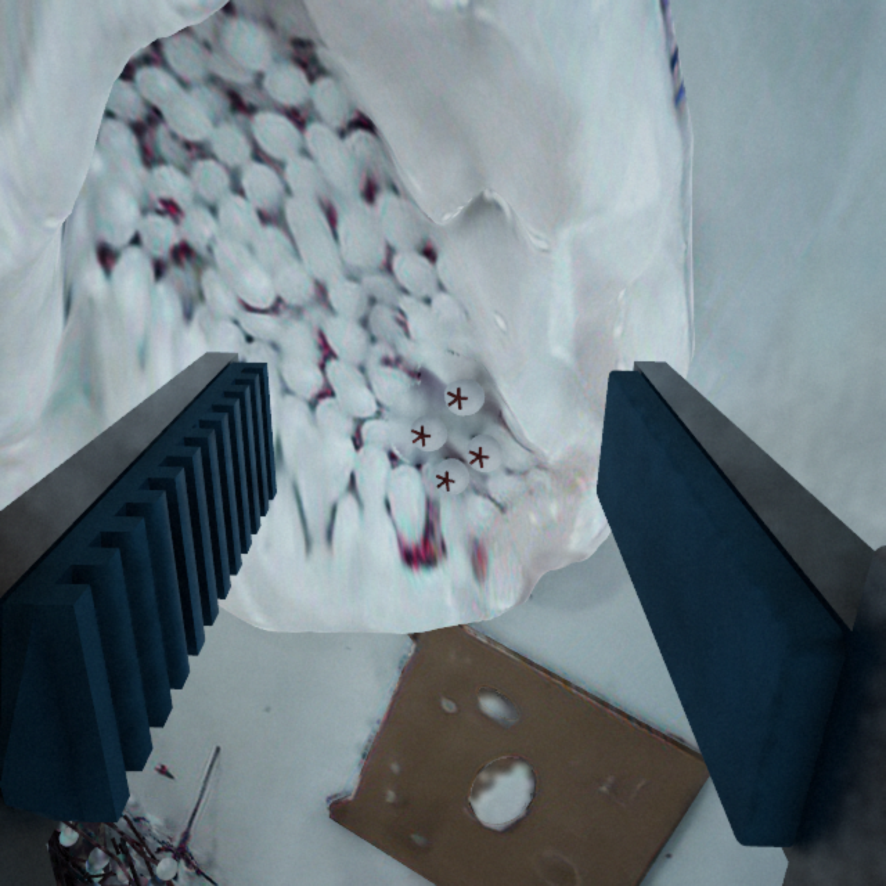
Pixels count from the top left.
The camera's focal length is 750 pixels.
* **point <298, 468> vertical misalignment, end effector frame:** down by 8.8 cm
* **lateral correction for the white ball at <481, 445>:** right
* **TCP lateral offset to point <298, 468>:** left by 5.7 cm
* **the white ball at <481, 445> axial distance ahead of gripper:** 17.9 cm
